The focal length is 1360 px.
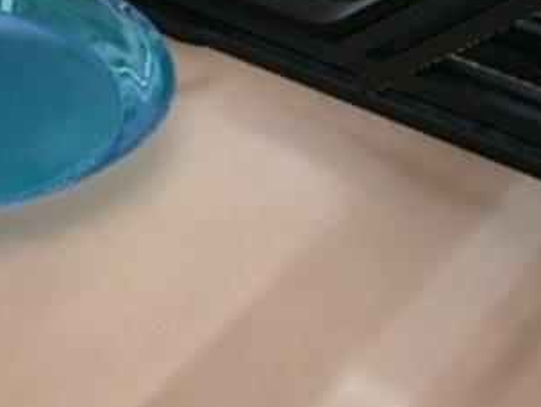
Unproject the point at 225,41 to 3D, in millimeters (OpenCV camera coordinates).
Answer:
(-15, -56, 466)

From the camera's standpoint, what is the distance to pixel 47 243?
37.2 centimetres

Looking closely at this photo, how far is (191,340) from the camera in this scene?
1.143 feet

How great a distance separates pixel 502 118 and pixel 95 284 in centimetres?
14.2

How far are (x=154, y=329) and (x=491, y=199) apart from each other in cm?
12.3

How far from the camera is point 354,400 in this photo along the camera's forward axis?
1.110ft

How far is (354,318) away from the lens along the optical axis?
363mm

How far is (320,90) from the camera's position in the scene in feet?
1.49

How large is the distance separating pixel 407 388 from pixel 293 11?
15.4 cm

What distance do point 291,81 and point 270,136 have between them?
3.6 cm

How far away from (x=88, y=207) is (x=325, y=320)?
0.254 ft

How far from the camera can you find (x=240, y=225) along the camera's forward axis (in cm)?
39.0

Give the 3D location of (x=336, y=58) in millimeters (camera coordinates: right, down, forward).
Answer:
(22, -48, 445)

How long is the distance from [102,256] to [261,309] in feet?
0.15

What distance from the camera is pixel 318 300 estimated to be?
1.206ft

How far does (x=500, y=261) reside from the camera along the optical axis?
1.287 feet

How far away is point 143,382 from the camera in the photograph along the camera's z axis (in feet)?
1.09

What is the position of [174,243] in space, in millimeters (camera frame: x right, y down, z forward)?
(-27, 11, 380)
